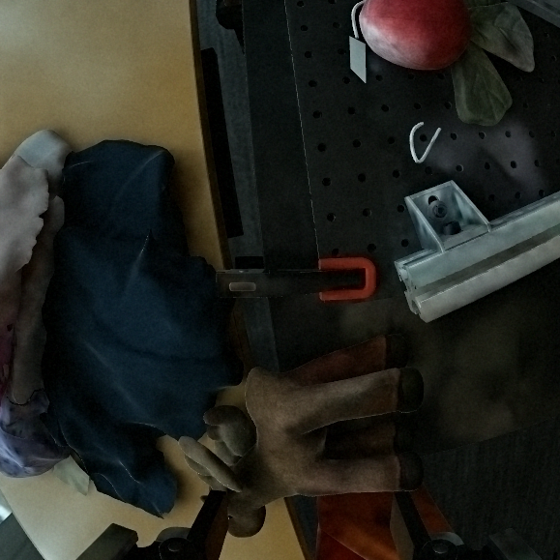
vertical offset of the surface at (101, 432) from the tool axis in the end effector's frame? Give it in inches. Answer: 1.5 in down
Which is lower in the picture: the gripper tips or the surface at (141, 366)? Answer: the gripper tips
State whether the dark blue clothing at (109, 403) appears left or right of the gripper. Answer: left
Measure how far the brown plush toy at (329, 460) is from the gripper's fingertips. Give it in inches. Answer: 4.0 in
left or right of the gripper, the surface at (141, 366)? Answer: left
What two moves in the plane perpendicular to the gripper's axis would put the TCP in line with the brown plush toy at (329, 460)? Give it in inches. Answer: 0.5 in to the right / 1.2 in down
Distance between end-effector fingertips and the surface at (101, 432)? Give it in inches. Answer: 8.8 in
